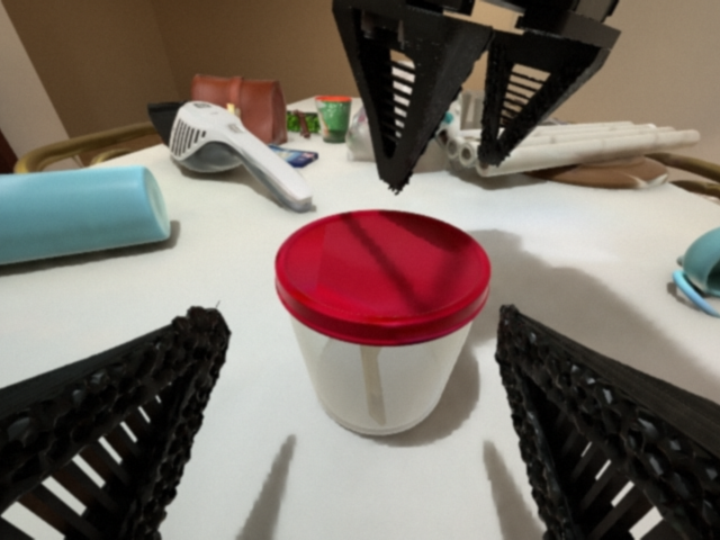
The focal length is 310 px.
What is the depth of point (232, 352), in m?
0.201
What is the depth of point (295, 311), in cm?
11.6
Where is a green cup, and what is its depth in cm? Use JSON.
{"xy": [331, 115], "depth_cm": 69.5}
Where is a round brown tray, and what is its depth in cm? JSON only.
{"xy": [612, 174], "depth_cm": 51.8}
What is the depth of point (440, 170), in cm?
56.7
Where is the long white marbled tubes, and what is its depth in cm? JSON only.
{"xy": [593, 151], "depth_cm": 53.4}
